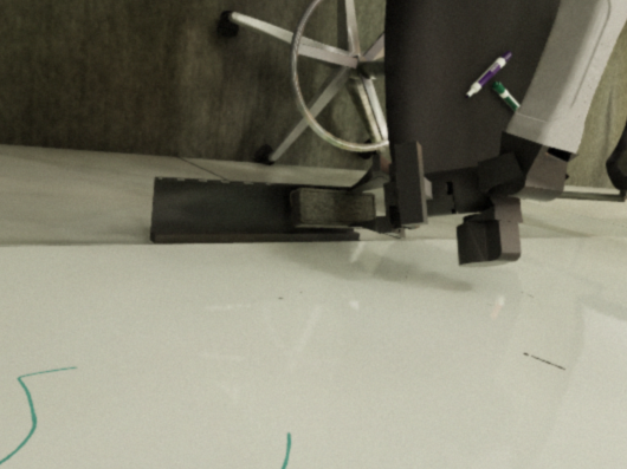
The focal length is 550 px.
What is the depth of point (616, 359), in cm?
50.0
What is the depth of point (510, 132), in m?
0.591
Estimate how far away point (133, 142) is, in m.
1.492
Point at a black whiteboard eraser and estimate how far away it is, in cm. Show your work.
Pixel: (324, 210)
Endpoints: (333, 190), (333, 228)
Size in pixels = 228 - 190 = 38 px
Physical size ~ 5.1 cm
Distance from the camera = focal length * physical size / size in pixels = 550 * 5.1 / 38 = 73.8 cm
